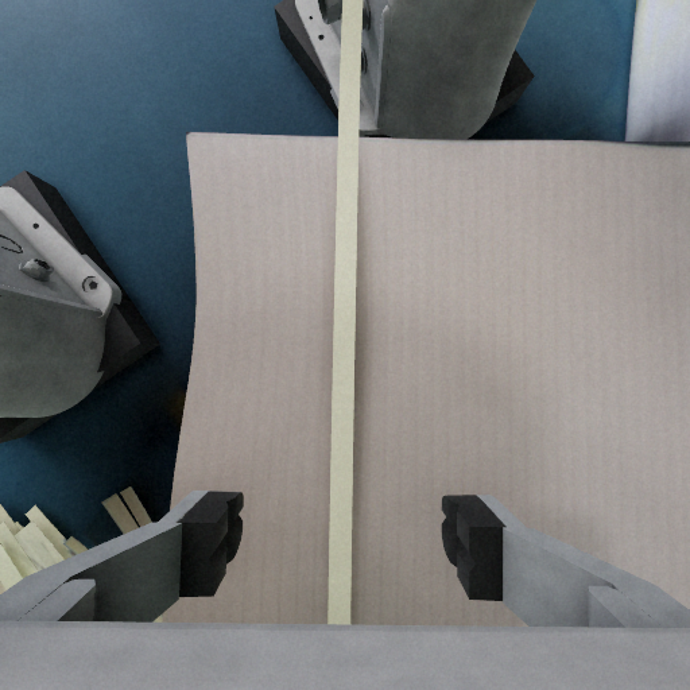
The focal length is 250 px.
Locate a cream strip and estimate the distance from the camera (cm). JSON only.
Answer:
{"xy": [340, 613], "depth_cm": 11.0}

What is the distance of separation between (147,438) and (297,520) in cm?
23.7

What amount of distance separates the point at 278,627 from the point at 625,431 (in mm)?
168

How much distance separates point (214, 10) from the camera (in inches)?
10.80

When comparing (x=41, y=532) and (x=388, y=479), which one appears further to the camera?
(x=41, y=532)

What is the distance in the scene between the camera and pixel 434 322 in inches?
4.79

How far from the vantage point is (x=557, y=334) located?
12.1cm

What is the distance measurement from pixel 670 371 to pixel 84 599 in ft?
0.715

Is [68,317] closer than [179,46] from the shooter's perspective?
Yes

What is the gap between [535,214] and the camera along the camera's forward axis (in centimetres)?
12.1

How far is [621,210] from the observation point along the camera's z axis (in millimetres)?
122

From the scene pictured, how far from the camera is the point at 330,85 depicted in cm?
24.3

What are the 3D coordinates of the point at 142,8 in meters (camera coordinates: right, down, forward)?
(-0.223, -0.369, 0.274)

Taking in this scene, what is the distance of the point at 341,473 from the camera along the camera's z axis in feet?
0.369

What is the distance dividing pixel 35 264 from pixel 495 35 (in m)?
0.383

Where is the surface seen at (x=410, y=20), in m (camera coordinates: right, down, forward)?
(0.043, -0.215, 0.165)

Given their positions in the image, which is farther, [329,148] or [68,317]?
[68,317]

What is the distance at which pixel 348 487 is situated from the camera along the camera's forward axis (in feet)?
0.369

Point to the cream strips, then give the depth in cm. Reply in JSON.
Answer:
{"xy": [119, 510], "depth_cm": 24.4}
